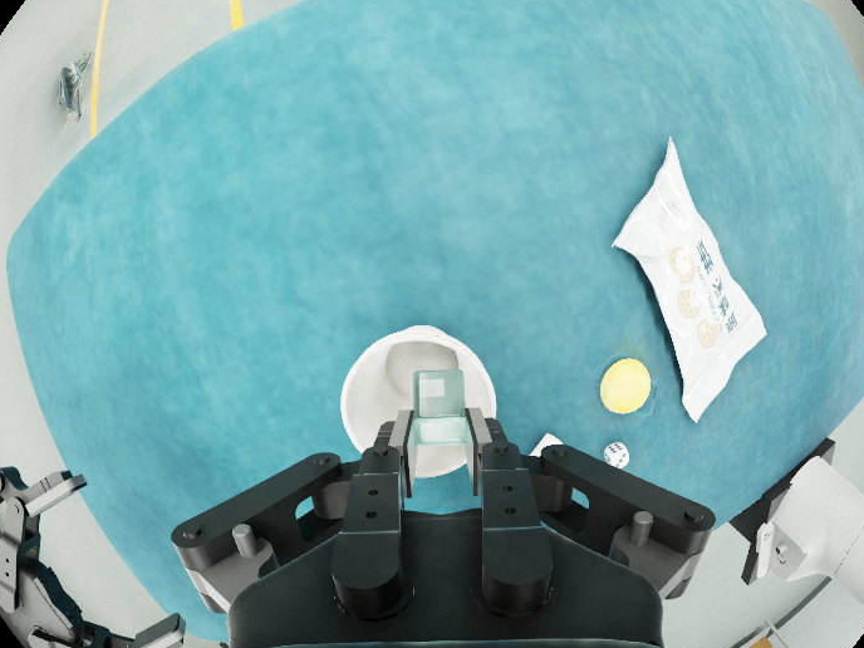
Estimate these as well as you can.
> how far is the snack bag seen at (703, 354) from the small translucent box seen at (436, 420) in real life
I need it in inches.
The straight-line distance between the small translucent box seen at (436, 420) and the snack bag seen at (703, 354) is 9.8 in.
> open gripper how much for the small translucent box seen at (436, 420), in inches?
The width of the small translucent box seen at (436, 420) is 0.9 in.
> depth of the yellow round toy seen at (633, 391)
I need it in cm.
The yellow round toy seen at (633, 391) appears at a camera distance of 25.3 cm.
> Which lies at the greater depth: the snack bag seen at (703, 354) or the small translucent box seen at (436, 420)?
Of the snack bag seen at (703, 354) and the small translucent box seen at (436, 420), the one sitting further away is the snack bag.
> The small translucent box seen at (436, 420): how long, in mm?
In the real world, the longest dimension of the small translucent box seen at (436, 420) is about 32 mm.
